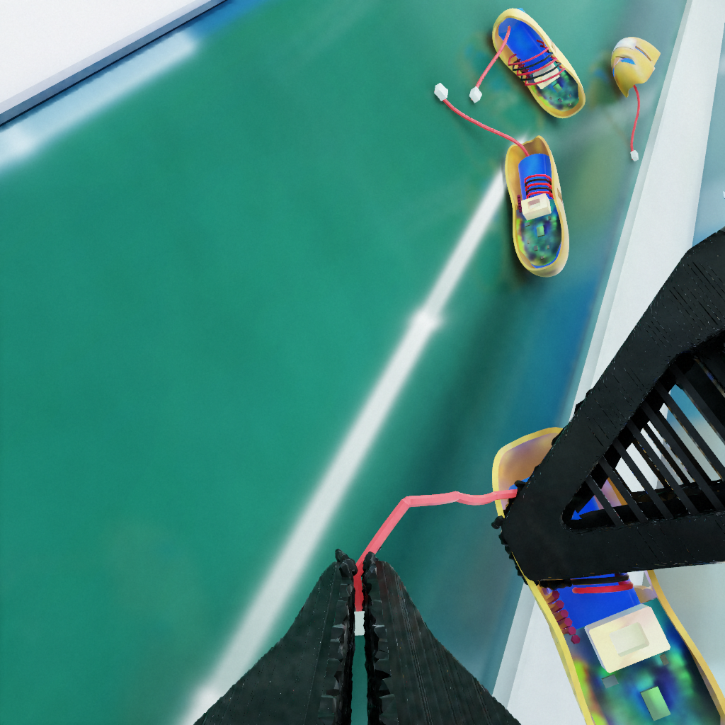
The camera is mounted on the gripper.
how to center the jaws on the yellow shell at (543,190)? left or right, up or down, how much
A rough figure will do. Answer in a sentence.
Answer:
Before approaching the yellow shell at (543,190), the arm must first move 11 cm right and 1 cm up.
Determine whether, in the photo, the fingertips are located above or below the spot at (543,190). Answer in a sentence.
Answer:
The fingertips appear below the spot at (543,190) in the photo.
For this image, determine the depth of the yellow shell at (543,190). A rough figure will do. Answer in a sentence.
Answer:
The scene depth at the yellow shell at (543,190) is 42 cm.
